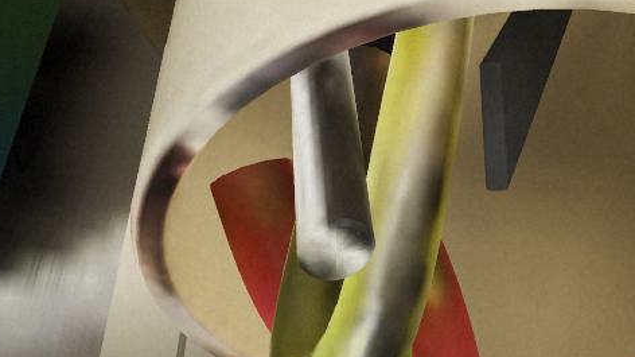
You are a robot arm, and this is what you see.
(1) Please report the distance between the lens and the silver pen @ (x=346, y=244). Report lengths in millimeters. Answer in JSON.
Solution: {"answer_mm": 71}
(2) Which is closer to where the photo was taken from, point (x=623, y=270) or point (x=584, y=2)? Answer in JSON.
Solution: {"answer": "point (x=584, y=2)"}
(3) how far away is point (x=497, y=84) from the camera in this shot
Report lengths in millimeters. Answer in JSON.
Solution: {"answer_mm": 111}
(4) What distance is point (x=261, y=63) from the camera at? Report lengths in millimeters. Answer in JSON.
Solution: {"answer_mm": 85}
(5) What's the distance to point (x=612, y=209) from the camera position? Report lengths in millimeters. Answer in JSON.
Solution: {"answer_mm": 145}
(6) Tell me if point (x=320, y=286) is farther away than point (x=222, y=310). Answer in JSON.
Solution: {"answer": false}
